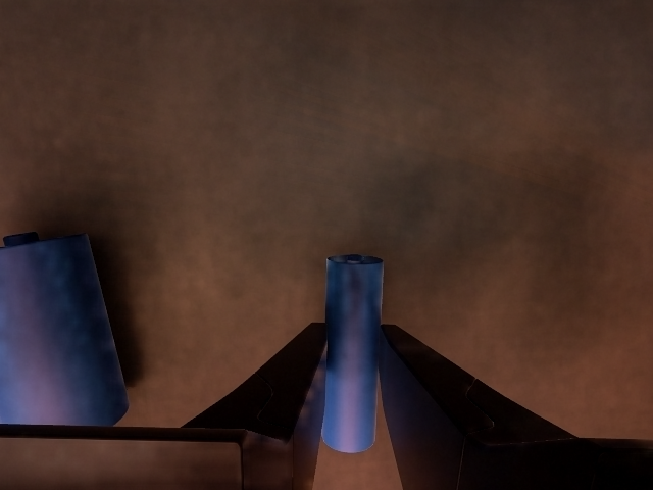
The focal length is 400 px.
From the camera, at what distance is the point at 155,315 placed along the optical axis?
0.138 metres

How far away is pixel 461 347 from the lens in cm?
14.0

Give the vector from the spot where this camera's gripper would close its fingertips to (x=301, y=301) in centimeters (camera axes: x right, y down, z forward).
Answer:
(-1.5, -0.7, 3.0)

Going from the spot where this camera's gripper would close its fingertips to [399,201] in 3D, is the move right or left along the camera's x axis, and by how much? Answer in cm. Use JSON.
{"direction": "right", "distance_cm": 1.8}

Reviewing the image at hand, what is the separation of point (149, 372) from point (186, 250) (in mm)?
45

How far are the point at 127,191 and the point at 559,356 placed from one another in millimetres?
157

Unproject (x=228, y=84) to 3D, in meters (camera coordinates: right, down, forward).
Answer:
(-0.031, -0.051, 0.128)

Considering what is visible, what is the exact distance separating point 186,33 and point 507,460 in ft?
0.450

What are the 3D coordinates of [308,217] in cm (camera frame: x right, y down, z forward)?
(-0.6, -0.9, 13.4)

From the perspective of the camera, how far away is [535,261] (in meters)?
0.136

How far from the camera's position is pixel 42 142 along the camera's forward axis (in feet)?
0.427

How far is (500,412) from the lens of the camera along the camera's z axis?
0.060 meters

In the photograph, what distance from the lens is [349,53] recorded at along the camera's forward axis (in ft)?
0.416

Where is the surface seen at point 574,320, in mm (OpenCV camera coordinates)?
(85, 26, 138)

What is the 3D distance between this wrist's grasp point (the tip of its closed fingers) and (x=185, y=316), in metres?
0.062

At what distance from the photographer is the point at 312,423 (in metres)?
0.075

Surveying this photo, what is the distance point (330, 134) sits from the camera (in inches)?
5.12

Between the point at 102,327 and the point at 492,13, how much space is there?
15.3cm

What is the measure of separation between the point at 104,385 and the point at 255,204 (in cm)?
7.0

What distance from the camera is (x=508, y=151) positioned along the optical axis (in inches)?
5.16

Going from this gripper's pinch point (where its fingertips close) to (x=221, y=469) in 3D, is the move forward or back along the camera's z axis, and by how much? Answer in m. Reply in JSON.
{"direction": "back", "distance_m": 0.075}

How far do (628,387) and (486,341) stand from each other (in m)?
0.053
